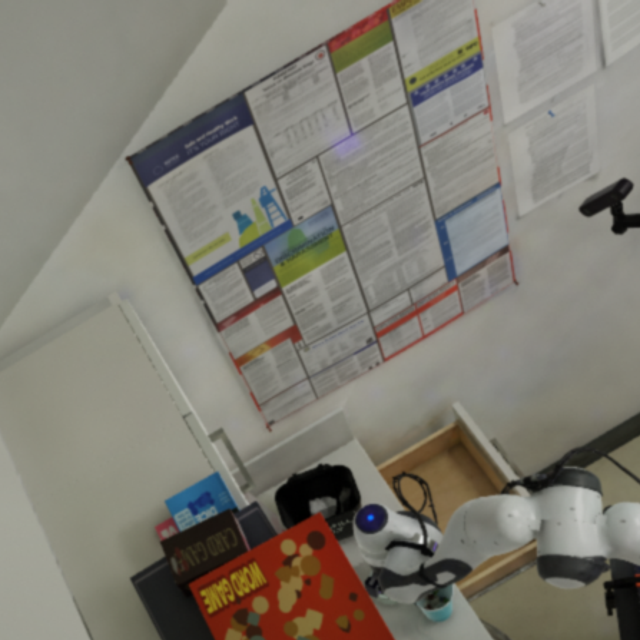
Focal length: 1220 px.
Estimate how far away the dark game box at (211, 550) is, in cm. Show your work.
True size ~ 12.5 cm
Edges: (170, 571), (244, 535)
Apparent size = sqrt((244 - 170)**2 + (571 - 535)**2) = 82 px
Depth = focal length * true size / apparent size = 1220 * 12.5 / 82 = 186.0 cm
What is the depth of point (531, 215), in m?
2.672
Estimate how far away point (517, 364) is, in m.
3.118
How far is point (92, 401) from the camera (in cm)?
220.5
